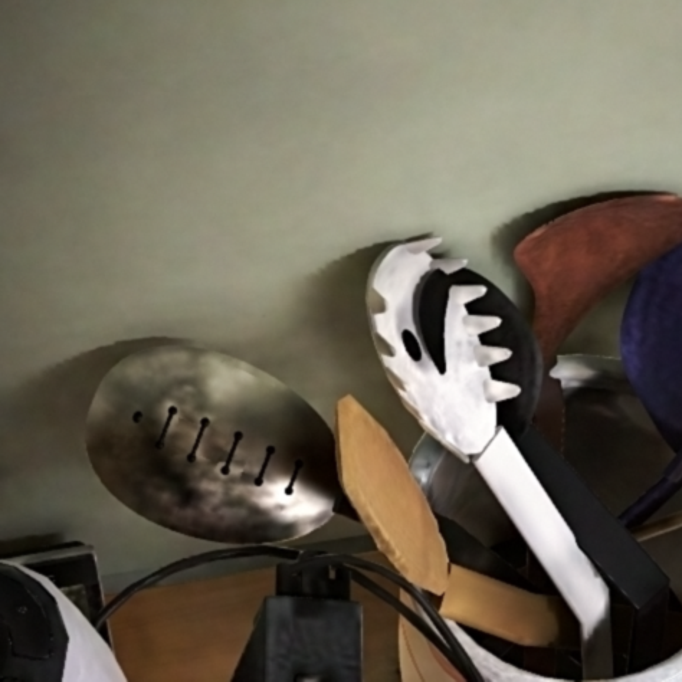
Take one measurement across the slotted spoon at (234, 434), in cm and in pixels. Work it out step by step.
True span ≈ 6.5 cm
Opposite edges: (200, 539), (257, 368)
Apparent span = √((257 − 200)² + (539 − 368)²) = 180 px
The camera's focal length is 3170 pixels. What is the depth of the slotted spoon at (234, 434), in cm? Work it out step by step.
Depth = focal length × true span ÷ apparent span = 3170 × 6.5 ÷ 180 = 114.5 cm
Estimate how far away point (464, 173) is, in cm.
107.7
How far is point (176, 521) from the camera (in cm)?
113.3
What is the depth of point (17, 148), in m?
1.003
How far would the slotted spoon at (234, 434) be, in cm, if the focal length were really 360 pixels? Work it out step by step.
Depth = focal length × true span ÷ apparent span = 360 × 6.5 ÷ 180 = 13.0 cm
